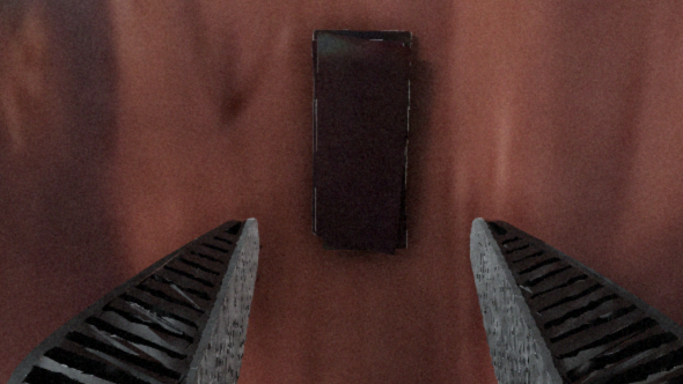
- range to the spot at pixel (229, 264) (centimeters): 10
- Euclidean the dark rectangular block seen at (358, 167)–the spot at pixel (190, 245) (centimeters): 5
- the spot at pixel (395, 65)–the spot at pixel (232, 336) distance (centimeters): 8
- camera-to-spot at pixel (190, 245) distance (centimeters): 11
- the dark rectangular block seen at (358, 167) z-depth (centimeters): 15
- the spot at pixel (395, 65) range from camera (centimeters): 14
- farther target (the spot at pixel (232, 336), the spot at pixel (380, 159)): spot at pixel (380, 159)
